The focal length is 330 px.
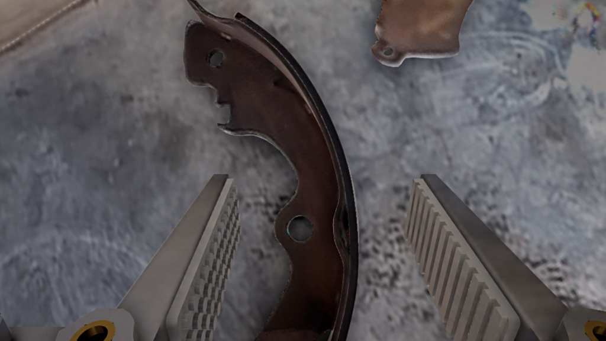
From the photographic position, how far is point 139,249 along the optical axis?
0.169 metres

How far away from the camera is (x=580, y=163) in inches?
5.52

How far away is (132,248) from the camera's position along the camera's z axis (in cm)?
17.0

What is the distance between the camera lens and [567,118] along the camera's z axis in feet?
0.472

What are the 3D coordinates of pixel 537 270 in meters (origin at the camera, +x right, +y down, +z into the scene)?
(0.096, 0.041, 0.137)

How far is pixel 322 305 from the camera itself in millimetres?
129

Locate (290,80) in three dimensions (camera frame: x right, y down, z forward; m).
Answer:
(-0.005, -0.039, 0.144)

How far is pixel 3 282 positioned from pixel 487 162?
25.4cm

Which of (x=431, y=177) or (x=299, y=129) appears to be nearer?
(x=431, y=177)

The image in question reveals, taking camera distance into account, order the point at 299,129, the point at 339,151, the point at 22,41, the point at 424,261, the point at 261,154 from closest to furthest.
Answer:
1. the point at 424,261
2. the point at 339,151
3. the point at 299,129
4. the point at 261,154
5. the point at 22,41

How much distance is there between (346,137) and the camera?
160mm

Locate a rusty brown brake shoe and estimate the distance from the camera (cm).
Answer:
(290, 119), 14.4 cm

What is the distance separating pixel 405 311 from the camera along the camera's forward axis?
143 millimetres

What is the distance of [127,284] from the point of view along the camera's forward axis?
16.7 centimetres

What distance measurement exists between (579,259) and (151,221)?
0.632 feet

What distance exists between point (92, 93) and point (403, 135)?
0.172m

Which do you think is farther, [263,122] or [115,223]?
[115,223]

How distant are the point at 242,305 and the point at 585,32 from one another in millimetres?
198
